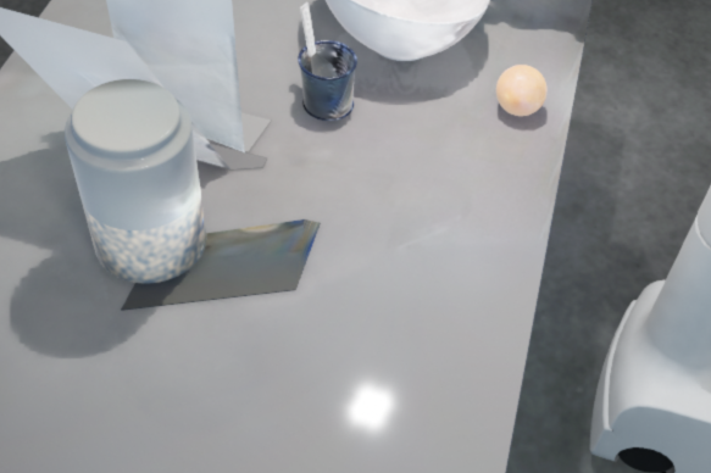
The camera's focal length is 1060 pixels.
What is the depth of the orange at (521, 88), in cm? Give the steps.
True span ≈ 8.4 cm
Edge pixels: (521, 64), (521, 115)
Span in the image = 115 - 64 = 51 px
Depth = focal length × true span / span in the image = 1060 × 8.4 / 51 = 174.6 cm
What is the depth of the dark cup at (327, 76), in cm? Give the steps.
True span ≈ 13.0 cm
Edge pixels: (327, 40), (327, 120)
Span in the image = 120 - 40 = 80 px
Depth = focal length × true span / span in the image = 1060 × 13.0 / 80 = 172.2 cm
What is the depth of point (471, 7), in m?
1.874
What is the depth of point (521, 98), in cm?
174.9
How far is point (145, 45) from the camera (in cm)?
159.3
